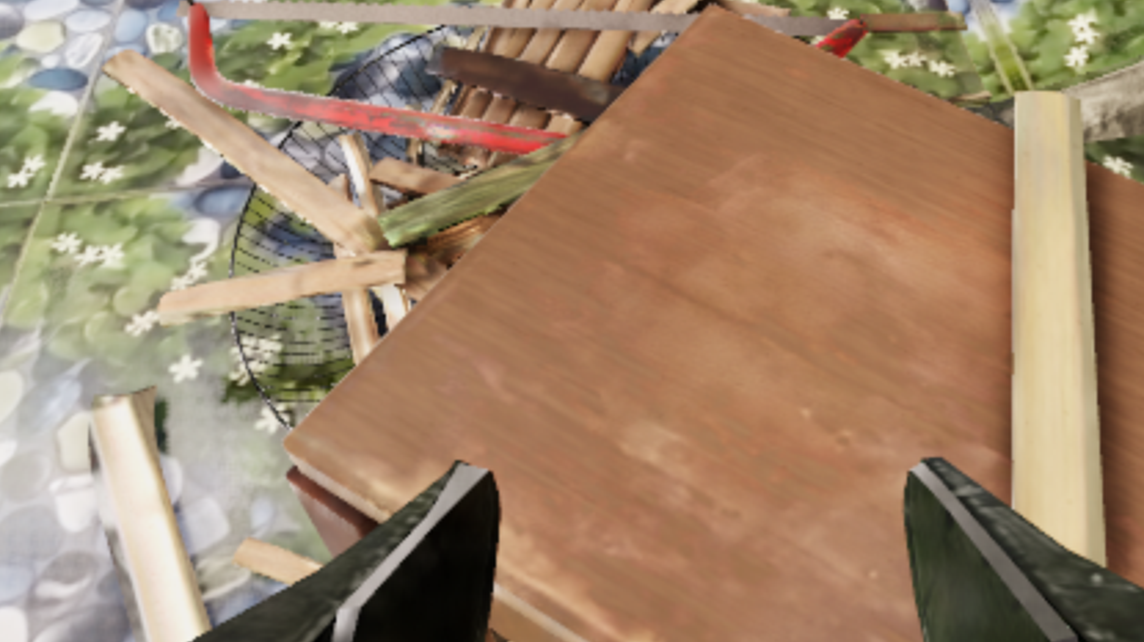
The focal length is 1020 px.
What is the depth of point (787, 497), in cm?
26.4
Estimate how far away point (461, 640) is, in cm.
12.6
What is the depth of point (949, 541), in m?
0.119
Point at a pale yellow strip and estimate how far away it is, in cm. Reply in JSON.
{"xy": [1048, 191], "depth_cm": 31.9}
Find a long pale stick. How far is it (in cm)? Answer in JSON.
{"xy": [180, 604], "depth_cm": 62.0}
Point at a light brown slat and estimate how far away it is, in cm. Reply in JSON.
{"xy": [274, 290], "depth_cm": 69.4}
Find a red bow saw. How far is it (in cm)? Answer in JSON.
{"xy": [401, 125], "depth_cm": 79.1}
